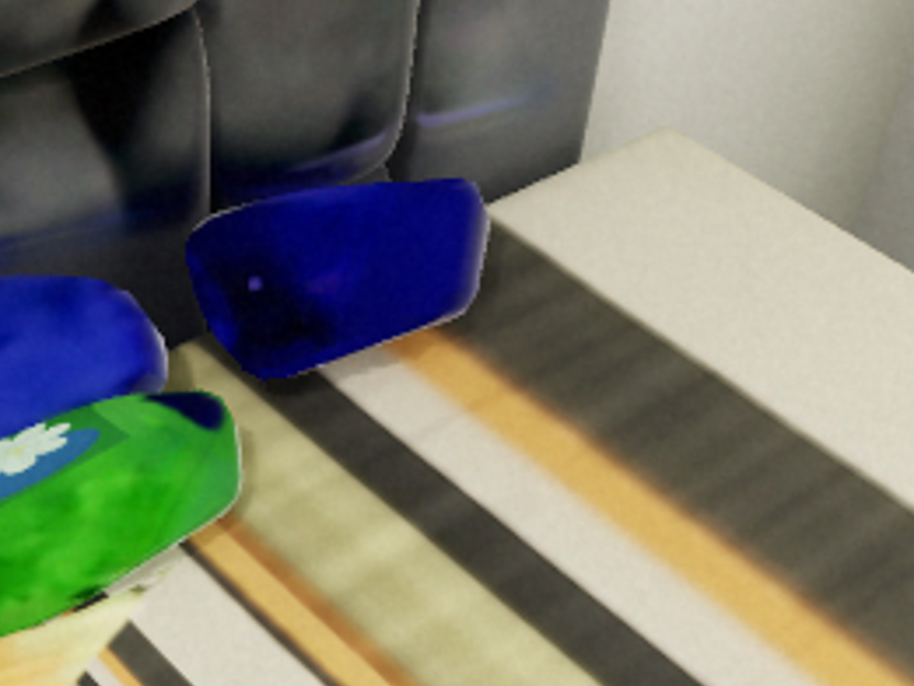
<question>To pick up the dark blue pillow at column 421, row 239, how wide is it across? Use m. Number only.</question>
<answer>0.17</answer>
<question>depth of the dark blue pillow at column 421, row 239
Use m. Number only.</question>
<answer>1.67</answer>
